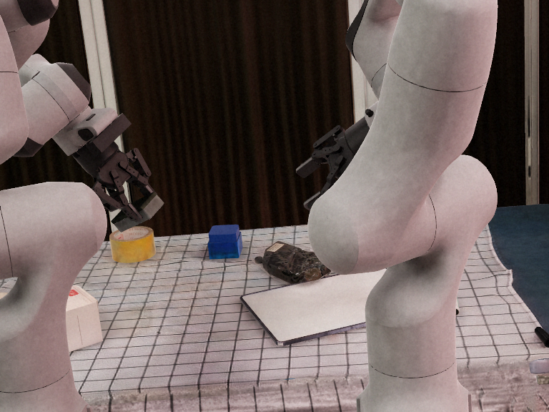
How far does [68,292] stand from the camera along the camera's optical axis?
48.97 inches

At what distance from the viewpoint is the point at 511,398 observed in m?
1.538

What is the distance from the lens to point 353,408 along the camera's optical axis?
5.060 ft

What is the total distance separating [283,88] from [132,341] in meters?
0.925

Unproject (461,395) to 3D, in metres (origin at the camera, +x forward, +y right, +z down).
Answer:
(1.224, 0.234, 0.237)

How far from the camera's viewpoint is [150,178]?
2534mm

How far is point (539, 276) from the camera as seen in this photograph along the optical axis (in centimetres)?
182.4

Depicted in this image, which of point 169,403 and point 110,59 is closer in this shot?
point 169,403

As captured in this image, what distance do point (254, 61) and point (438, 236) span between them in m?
1.347

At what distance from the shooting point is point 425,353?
116.9cm

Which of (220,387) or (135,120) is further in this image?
(135,120)

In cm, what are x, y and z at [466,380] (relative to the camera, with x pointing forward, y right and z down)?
(153.6, 30.2, 27.4)

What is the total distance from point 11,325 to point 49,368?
0.077 m

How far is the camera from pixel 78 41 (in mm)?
2404

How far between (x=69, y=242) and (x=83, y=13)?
130.9 centimetres

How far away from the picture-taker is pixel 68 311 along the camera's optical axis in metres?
1.666

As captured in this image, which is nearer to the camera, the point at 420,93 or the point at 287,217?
the point at 420,93
